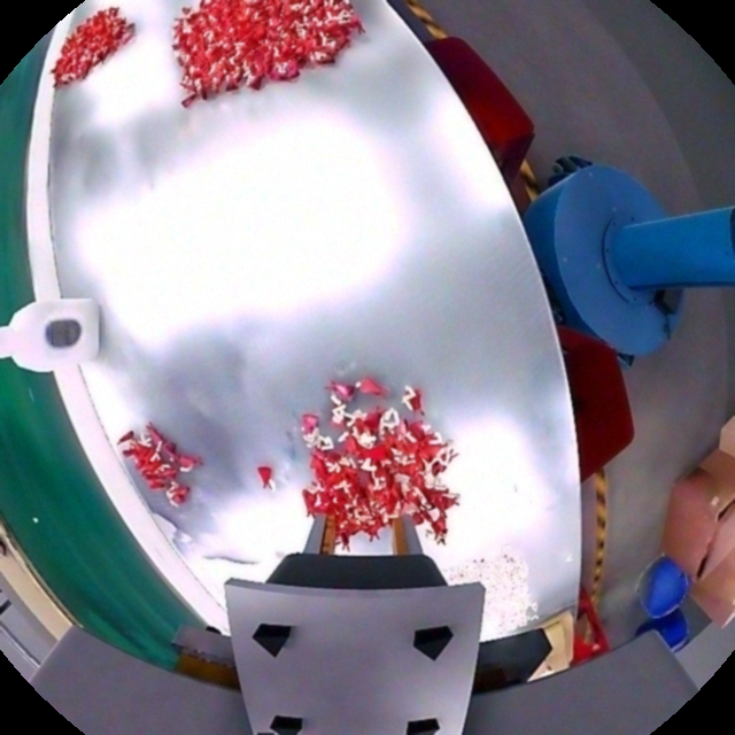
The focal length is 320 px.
Q1. Next: depth of pixel (649, 334) minus depth of pixel (287, 495). [inches]
A1. 19.1

Q2. Which is closer: pixel (339, 433), pixel (589, 543)?
A2. pixel (339, 433)

Q3. I'd like the distance from the camera to the white glue bottle @ (40, 330). [inches]
A3. 4.3

